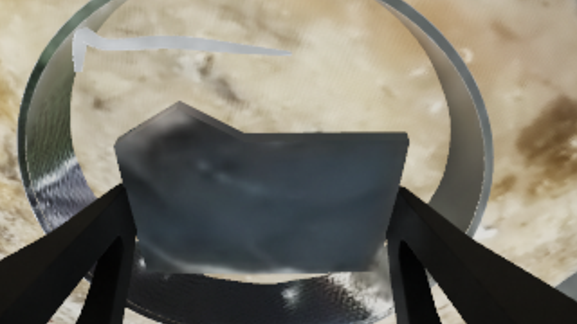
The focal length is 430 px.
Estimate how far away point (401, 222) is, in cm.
10.4
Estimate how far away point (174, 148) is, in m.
0.101
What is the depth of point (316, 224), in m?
0.115
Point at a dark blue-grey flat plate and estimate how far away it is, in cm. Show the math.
Position in the image: (199, 189)
Edge pixels: (122, 180), (391, 217)
Size in pixels = √((391 - 122)² + (217 - 180)²) = 272 px
Actual size ≈ 7.2 cm
Distance = focal length × actual size / size in pixels = 430 × 7.2 / 272 = 11.4 cm
